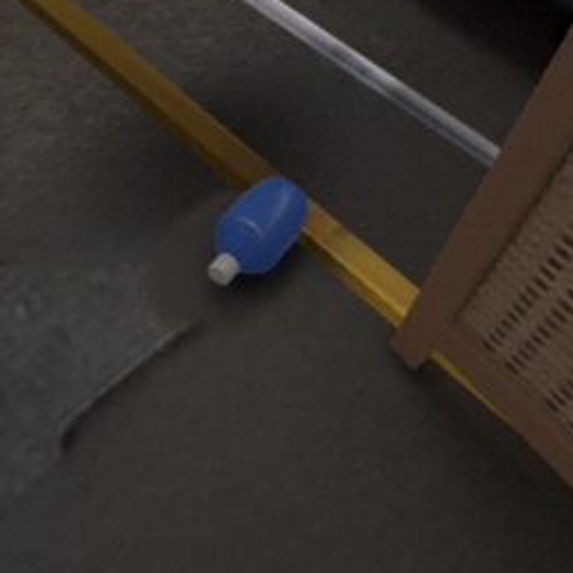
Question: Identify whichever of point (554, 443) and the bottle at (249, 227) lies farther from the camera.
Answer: the bottle at (249, 227)

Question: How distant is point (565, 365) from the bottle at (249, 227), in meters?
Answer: about 0.278 metres

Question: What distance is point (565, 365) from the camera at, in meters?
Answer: about 0.502 metres

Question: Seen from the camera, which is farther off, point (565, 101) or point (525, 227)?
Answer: point (525, 227)

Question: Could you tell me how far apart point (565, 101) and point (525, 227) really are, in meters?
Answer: about 0.104 metres

